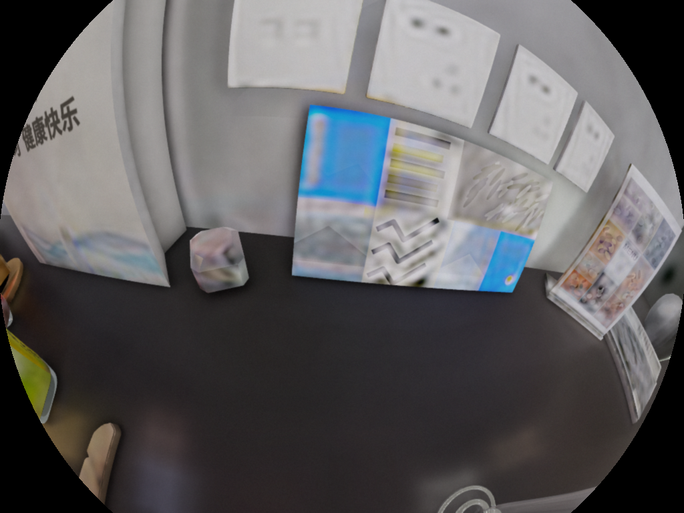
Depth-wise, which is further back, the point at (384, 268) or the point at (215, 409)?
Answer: The point at (384, 268).
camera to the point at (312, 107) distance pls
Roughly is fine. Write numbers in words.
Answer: Fourteen centimetres.
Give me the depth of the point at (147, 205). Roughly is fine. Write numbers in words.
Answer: Fifteen centimetres.
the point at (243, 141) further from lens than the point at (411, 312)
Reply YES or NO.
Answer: NO.
